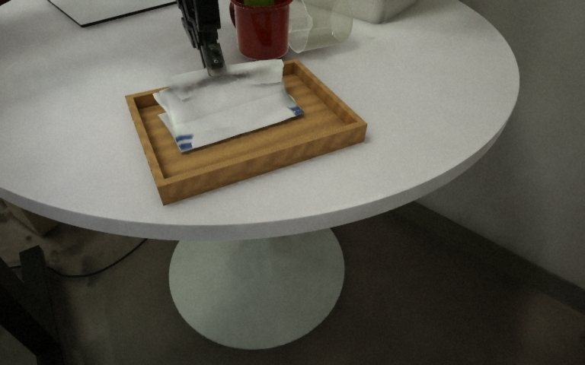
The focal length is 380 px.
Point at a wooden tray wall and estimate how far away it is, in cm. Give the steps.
Position in the image: (254, 163)
Opposite edges: (167, 188), (360, 130)
Apparent size = sqrt((360 - 167)^2 + (188 - 130)^2) = 202 px
Actual size: about 21.3 cm
Distance = focal length * actual size / apparent size = 380 * 21.3 / 202 = 40.1 cm
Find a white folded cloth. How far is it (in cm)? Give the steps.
Position in the image: (188, 115)
Opposite edges: (160, 119), (284, 81)
Apparent size = sqrt((284 - 160)^2 + (119 - 81)^2) = 130 px
Actual size: about 15.4 cm
Distance = focal length * actual size / apparent size = 380 * 15.4 / 130 = 45.0 cm
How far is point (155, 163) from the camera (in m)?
0.366
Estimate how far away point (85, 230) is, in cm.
126.9
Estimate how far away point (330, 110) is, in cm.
46.9
